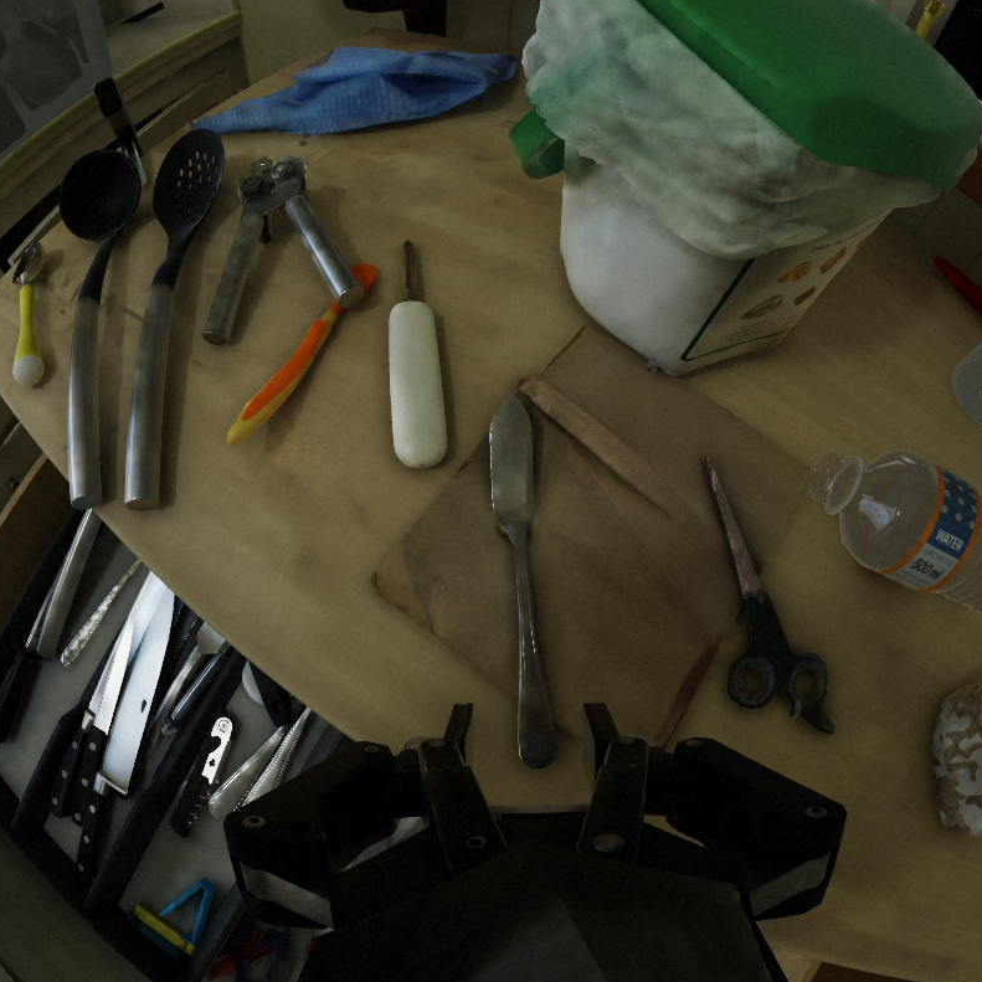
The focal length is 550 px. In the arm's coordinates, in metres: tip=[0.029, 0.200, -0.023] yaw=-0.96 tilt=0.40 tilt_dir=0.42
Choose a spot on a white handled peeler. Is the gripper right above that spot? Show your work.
White handled peeler: at (410, 390)
Spot straight below the gripper: (516, 726)
Offset right in the image ~ -0.059 m
Offset up in the image ~ 0.171 m
Image right, in the arm's axes = (cos(yaw), sin(yaw)) = (cos(-0.96), sin(-0.96)) = (0.574, -0.819)
Image up, in the arm's axes = (-sin(yaw), cos(yaw)) = (0.819, 0.574)
Move = offset right * image right + offset up * image up = -0.059 * (0.574, -0.819) + 0.171 * (0.819, 0.574) = (0.106, 0.146) m
New position = tip + move = (0.029, 0.200) + (0.106, 0.146) = (0.135, 0.346) m
Length of the move = sqrt(0.106**2 + 0.146**2) = 0.180 m
Lined up (within 0.02 m)? 0.180 >= 0.02, so no
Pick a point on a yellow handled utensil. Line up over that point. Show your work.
Yellow handled utensil: at (30, 376)
Spot straight below the gripper: (516, 726)
Offset right in the image ~ -0.353 m
Offset up in the image ~ 0.191 m
Image right, in the arm's axes = (cos(yaw), sin(yaw)) = (cos(-0.96), sin(-0.96)) = (0.574, -0.819)
Image up, in the arm's axes = (-sin(yaw), cos(yaw)) = (0.819, 0.574)
Move = offset right * image right + offset up * image up = -0.353 * (0.574, -0.819) + 0.191 * (0.819, 0.574) = (-0.046, 0.399) m
New position = tip + move = (0.029, 0.200) + (-0.046, 0.399) = (-0.017, 0.599) m
Length of the move = sqrt((-0.046)**2 + 0.399**2) = 0.402 m
Lined up before moving (within 0.02 m)? 0.402 >= 0.02, so no
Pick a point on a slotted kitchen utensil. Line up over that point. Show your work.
Slotted kitchen utensil: at (150, 343)
Spot straight below the gripper: (516, 726)
Offset right in the image ~ -0.231 m
Offset up in the image ~ 0.201 m
Image right, in the arm's axes = (cos(yaw), sin(yaw)) = (cos(-0.96), sin(-0.96)) = (0.574, -0.819)
Image up, in the arm's axes = (-sin(yaw), cos(yaw)) = (0.819, 0.574)
Move = offset right * image right + offset up * image up = -0.231 * (0.574, -0.819) + 0.201 * (0.819, 0.574) = (0.032, 0.305) m
New position = tip + move = (0.029, 0.200) + (0.032, 0.305) = (0.061, 0.505) m
Length of the move = sqrt(0.032**2 + 0.305**2) = 0.307 m
Lined up before moving (within 0.02 m)? 0.307 >= 0.02, so no
